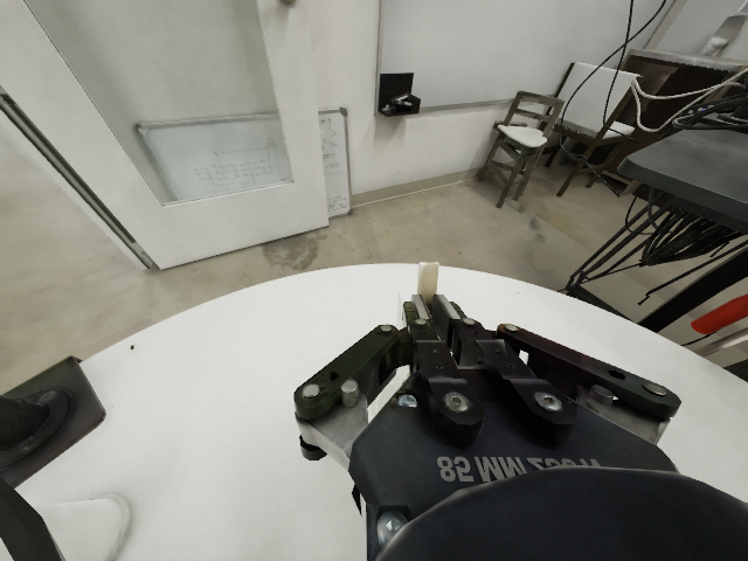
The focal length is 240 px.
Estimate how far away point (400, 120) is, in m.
1.453
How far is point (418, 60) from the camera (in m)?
1.262
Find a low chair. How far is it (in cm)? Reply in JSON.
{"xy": [518, 139], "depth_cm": 158.0}
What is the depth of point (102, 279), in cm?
118.7
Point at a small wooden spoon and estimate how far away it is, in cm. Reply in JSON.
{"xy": [424, 289], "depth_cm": 16.3}
